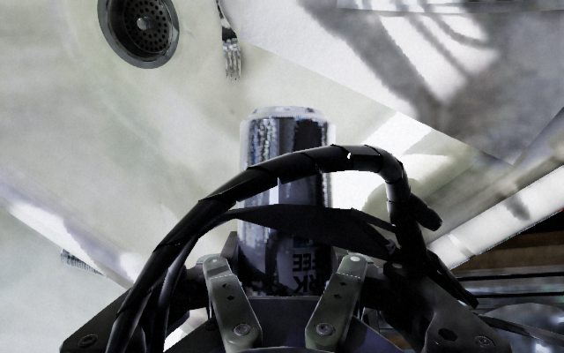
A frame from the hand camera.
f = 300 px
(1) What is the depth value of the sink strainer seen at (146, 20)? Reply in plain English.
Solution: Judging by eye, the sink strainer seen at (146, 20) is 15.5 inches from the camera.
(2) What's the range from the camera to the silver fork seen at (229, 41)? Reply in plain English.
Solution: The camera depth at the silver fork seen at (229, 41) is 14.5 inches.
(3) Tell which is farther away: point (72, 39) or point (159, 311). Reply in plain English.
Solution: Between point (72, 39) and point (159, 311), the one lying at greater depth is point (72, 39).
